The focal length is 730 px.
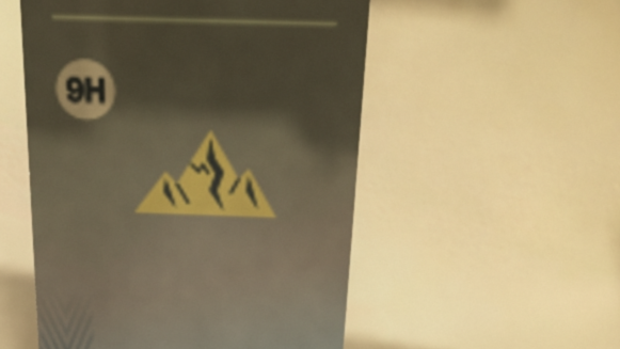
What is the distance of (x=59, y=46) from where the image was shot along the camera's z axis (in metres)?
0.19

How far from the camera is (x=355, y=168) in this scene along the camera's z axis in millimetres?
204

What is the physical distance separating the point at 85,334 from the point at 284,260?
0.06 metres

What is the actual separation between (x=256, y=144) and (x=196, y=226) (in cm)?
2.9

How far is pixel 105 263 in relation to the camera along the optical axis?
0.20 meters

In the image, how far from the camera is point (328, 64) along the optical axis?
0.648ft

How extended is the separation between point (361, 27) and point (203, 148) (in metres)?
0.05

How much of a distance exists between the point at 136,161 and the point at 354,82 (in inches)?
2.50

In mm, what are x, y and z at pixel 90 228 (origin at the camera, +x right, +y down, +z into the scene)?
(-63, 15, 203)

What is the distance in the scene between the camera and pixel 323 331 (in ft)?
0.70

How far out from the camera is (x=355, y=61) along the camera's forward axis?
0.20m

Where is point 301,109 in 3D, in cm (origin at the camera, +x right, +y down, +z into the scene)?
(-0.2, -1.7, 20.0)

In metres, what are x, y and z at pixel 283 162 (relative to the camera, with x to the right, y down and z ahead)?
(-0.007, -0.003, 0.202)

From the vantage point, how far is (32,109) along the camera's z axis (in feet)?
0.64

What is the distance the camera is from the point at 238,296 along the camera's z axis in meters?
0.21

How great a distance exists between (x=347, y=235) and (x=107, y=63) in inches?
3.21

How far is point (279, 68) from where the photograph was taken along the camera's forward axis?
7.75 inches

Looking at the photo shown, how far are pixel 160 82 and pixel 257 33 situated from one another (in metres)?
0.03
